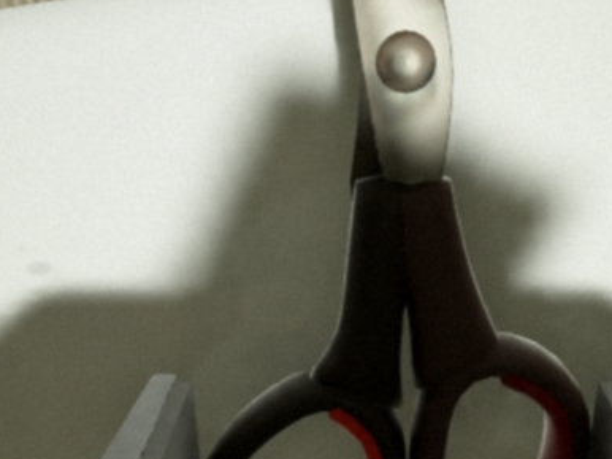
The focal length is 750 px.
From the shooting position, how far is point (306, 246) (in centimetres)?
18.7

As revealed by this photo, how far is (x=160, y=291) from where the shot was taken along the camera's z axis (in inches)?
7.57

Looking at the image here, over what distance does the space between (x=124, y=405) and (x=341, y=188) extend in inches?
3.23

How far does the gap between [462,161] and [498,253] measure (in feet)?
0.082

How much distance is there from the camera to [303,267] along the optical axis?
18.8 cm

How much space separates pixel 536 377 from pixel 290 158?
8.3 cm

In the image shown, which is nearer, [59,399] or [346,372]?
[346,372]

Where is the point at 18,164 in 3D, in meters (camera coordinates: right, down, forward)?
(-0.069, -0.016, 0.187)

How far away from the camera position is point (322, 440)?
0.199 m

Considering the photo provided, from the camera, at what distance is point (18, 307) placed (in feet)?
0.644

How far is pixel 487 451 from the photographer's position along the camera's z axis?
0.196 metres

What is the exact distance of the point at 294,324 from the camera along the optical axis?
0.629 ft

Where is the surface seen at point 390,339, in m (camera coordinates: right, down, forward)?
(0.015, 0.019, 0.126)

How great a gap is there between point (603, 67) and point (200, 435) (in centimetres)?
13.8

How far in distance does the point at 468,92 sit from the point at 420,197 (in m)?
0.064

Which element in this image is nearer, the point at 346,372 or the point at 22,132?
the point at 346,372

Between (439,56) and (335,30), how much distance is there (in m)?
0.061

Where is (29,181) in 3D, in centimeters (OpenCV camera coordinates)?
(-6.7, -1.1, 18.8)

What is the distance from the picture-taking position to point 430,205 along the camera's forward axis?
120 millimetres

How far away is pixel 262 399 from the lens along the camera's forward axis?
0.134 meters
